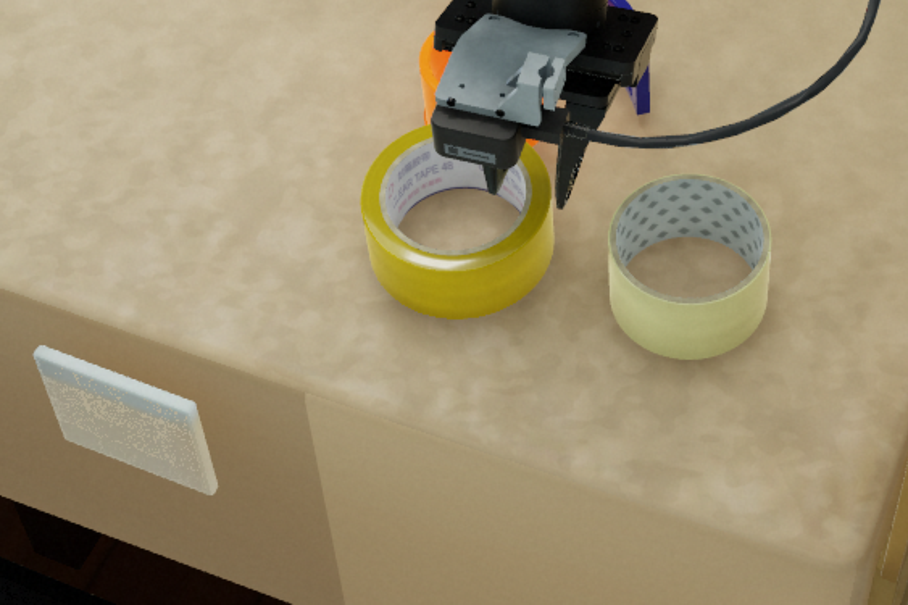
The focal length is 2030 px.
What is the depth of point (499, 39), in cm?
97.0
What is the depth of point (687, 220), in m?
1.11
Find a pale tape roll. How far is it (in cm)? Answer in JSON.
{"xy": [734, 315], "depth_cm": 105.2}
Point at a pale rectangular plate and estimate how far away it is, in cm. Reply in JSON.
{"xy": [123, 404], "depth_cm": 109.6}
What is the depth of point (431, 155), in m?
1.12
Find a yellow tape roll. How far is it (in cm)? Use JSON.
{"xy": [468, 281], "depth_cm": 107.0}
